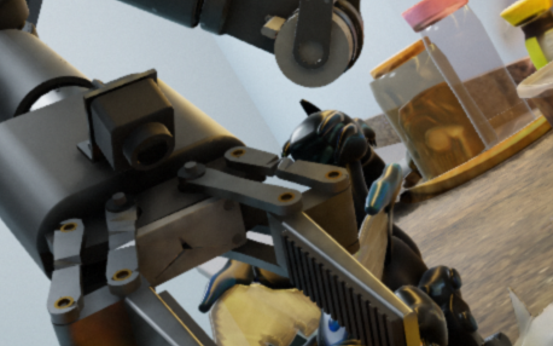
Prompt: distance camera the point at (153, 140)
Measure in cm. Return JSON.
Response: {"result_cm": 33.4}

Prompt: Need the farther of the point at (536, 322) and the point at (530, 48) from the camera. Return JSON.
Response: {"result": "point at (530, 48)"}

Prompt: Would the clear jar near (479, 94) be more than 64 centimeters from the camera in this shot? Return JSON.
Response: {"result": true}

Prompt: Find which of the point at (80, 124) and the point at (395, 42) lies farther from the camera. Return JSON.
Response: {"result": "point at (395, 42)"}

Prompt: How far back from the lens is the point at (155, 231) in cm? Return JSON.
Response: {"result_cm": 33.6}

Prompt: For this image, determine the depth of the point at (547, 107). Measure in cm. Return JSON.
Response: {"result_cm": 102.6}

